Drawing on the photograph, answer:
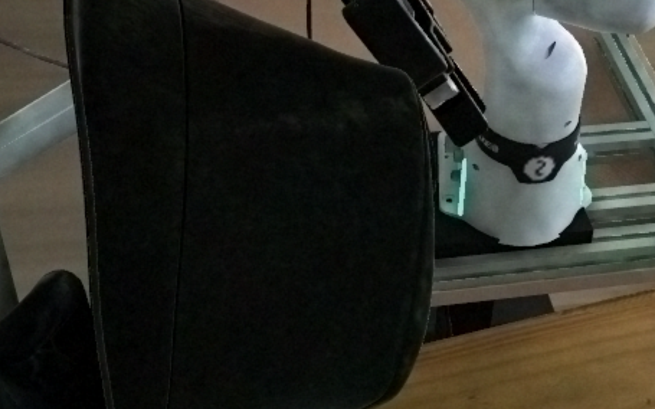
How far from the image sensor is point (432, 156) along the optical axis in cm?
128.8

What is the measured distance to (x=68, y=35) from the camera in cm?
37.1

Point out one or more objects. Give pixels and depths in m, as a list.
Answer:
- black hat (262, 311): 0.439 m

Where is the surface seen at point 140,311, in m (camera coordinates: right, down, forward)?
(-0.060, 0.035, 0.404)

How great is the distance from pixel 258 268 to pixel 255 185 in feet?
0.102

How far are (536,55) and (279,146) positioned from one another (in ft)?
2.897

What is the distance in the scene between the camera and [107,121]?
386 millimetres

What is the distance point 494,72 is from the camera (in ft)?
4.209

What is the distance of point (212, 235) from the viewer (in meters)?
0.410

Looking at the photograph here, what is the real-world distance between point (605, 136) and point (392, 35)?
101.0 centimetres

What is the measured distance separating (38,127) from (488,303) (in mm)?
1422

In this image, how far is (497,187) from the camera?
1366mm

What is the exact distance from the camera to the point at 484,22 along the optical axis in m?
1.241

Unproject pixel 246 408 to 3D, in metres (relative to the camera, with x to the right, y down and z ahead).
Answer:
(-0.030, 0.078, 0.474)

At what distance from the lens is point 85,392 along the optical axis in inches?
19.78
